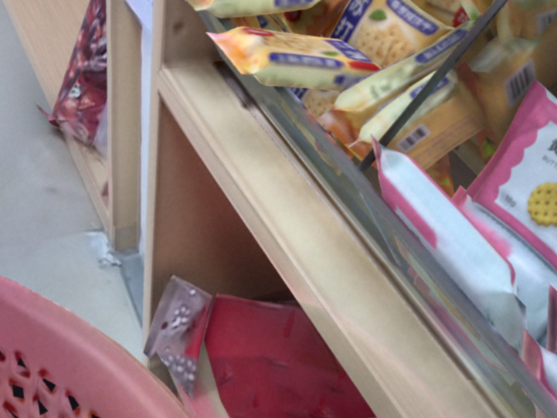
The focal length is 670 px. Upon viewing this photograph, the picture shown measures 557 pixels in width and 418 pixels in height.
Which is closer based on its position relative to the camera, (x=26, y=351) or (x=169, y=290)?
(x=26, y=351)

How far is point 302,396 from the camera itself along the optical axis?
0.477 metres

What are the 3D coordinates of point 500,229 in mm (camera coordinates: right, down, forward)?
(89, 8, 267)

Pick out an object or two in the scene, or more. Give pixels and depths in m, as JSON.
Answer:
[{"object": "butter cookie packet", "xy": [466, 263], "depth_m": 0.212}, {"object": "soda cracker packet", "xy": [330, 62], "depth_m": 0.298}]

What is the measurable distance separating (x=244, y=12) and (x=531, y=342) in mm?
211

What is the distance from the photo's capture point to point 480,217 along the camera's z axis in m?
0.275

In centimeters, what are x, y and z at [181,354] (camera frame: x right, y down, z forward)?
(-7.9, 11.8, 54.6)

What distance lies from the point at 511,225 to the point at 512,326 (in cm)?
5.7

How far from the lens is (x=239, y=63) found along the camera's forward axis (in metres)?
0.283

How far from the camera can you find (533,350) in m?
0.207

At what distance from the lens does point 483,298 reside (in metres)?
0.209

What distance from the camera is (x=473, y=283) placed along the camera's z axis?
0.209 m

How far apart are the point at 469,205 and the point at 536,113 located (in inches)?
1.83

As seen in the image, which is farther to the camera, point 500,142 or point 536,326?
point 500,142

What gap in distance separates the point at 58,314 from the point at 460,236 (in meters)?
0.156

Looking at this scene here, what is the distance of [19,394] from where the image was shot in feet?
1.252

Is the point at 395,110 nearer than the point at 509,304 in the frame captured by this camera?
No

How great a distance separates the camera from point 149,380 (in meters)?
0.248
